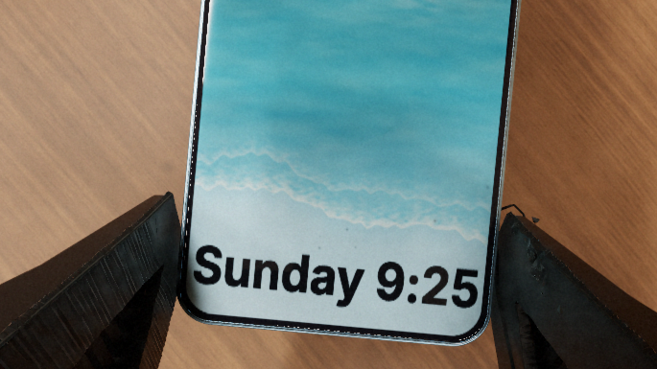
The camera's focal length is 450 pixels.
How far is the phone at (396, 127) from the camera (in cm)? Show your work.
Real size ≈ 7.0 cm
Opposite edges: (191, 109), (508, 137)
Apparent size = sqrt((508 - 191)^2 + (137 - 109)^2) = 318 px
Distance from the camera = focal length * real size / apparent size = 450 * 7.0 / 318 = 9.9 cm
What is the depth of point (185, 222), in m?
0.10
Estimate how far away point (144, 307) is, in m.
0.09
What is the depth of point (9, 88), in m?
0.17
